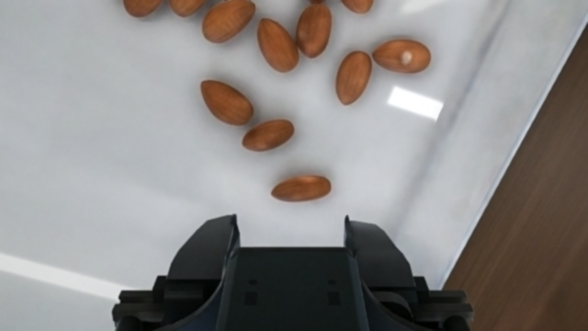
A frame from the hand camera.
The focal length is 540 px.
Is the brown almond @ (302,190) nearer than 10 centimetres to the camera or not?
no
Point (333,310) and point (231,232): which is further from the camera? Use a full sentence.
Seen from the camera, of point (333,310) and point (231,232) the further one is point (231,232).
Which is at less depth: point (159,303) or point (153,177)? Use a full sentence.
Between point (159,303) and point (153,177), the one more in the foreground is point (159,303).
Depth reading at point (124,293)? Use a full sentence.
Measured from the camera, point (124,293) is 15.7 centimetres away.
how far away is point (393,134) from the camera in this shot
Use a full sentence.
The distance from the camera to point (393,134) is 21.0 centimetres.
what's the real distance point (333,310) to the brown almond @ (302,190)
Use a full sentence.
Measured point to point, point (333,310) and the brown almond @ (302,190) are 11.0 centimetres apart.
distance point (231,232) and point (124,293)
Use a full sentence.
The distance from point (231,232) to point (124,293) is 3.8 centimetres.
